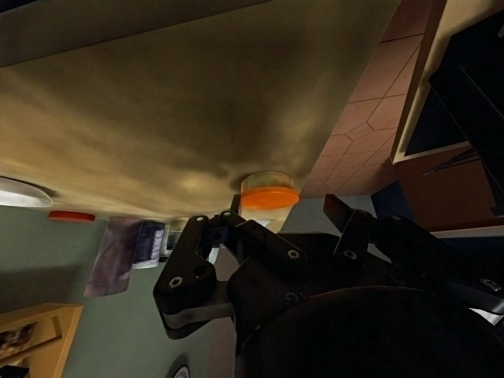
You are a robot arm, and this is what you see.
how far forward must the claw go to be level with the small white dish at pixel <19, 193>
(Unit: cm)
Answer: 0.5 cm from the fingertips.
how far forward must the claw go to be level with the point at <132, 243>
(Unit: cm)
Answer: 16.1 cm from the fingertips.
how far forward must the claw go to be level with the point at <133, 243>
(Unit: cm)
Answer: 16.2 cm from the fingertips.
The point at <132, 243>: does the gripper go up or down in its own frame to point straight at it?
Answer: The gripper should go down.
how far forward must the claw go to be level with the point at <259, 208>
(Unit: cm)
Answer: 4.2 cm from the fingertips.
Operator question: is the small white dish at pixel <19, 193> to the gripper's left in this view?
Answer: yes
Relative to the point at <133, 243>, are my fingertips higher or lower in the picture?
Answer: The fingertips are higher in the picture.
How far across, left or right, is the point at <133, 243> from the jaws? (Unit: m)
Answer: My estimate is 0.350 m to the left.
